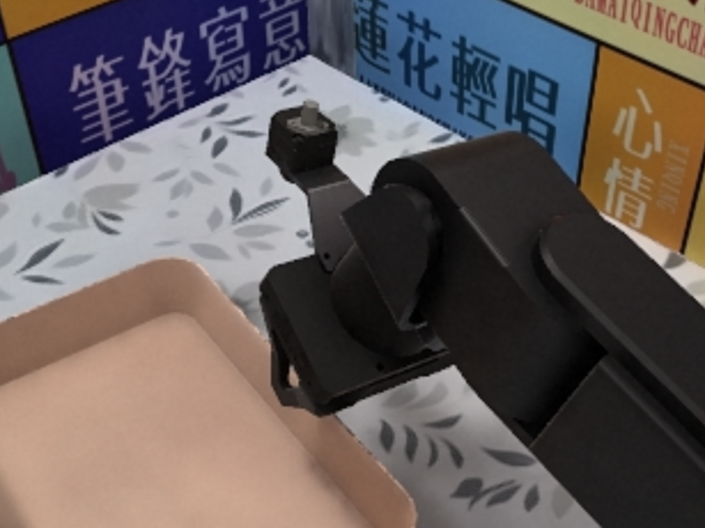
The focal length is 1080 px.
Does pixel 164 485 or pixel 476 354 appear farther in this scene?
pixel 164 485

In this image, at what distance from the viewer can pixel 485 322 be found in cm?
40.2

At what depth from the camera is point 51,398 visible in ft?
2.131

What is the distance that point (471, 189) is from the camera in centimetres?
40.6

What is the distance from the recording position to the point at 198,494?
0.591 meters

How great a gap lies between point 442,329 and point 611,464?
8.5 cm

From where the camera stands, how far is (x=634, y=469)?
14.65 inches

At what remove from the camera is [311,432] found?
23.81 inches

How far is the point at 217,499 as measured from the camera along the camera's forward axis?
0.589 metres

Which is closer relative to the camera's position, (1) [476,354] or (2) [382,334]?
(1) [476,354]

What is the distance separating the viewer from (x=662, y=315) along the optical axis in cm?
37.6

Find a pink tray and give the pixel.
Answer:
(106, 439)

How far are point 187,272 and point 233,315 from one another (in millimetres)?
54

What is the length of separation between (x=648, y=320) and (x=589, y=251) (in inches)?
1.29

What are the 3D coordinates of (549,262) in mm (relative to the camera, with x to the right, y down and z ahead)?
(69, 0, 378)

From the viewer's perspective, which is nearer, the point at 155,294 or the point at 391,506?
the point at 391,506

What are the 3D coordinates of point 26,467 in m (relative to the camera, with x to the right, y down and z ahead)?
(-0.183, 0.114, 0.609)

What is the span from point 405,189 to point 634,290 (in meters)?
0.093
